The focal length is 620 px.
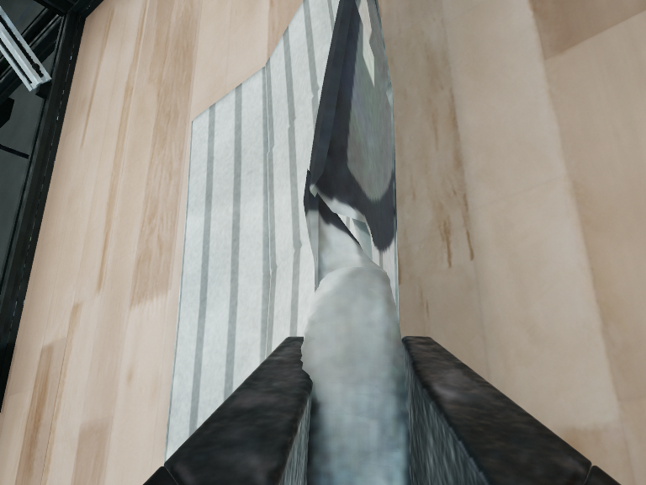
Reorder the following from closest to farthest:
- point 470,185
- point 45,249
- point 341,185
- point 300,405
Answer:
point 300,405
point 341,185
point 470,185
point 45,249

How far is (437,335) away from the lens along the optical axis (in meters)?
0.255

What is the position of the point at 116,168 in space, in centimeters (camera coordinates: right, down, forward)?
(-17.6, -6.3, 52.8)

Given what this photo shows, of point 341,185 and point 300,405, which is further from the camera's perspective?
point 341,185

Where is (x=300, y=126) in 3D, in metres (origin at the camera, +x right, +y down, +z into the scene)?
(-0.012, -0.060, 0.322)

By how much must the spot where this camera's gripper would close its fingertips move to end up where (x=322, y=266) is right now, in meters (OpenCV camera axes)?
(-0.005, -0.015, 0.008)

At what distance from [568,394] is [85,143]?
1.699 feet

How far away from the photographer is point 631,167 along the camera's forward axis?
0.732 ft

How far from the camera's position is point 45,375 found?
0.489m

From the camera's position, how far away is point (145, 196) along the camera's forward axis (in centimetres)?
47.4

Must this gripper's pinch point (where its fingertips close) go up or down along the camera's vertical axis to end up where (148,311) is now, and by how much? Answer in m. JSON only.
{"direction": "down", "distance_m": 0.028}

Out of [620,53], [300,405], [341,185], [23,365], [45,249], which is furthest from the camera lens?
[45,249]

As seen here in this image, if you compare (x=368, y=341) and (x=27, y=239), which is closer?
(x=368, y=341)

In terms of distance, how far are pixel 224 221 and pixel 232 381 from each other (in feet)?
0.324

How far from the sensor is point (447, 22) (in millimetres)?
312

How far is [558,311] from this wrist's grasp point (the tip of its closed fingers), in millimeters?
156

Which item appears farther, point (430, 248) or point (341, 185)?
point (430, 248)

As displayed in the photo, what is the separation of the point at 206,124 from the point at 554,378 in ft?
0.941

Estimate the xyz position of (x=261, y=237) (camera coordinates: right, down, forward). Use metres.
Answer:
(-0.034, -0.003, 0.336)

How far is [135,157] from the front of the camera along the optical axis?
510 millimetres

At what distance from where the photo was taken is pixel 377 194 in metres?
0.160

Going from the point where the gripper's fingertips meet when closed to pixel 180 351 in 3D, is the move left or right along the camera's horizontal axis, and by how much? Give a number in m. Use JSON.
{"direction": "left", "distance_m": 0.086}

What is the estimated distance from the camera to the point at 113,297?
45.6 centimetres

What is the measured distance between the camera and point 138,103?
0.542 metres

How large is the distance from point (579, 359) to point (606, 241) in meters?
0.043

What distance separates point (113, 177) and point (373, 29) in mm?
388
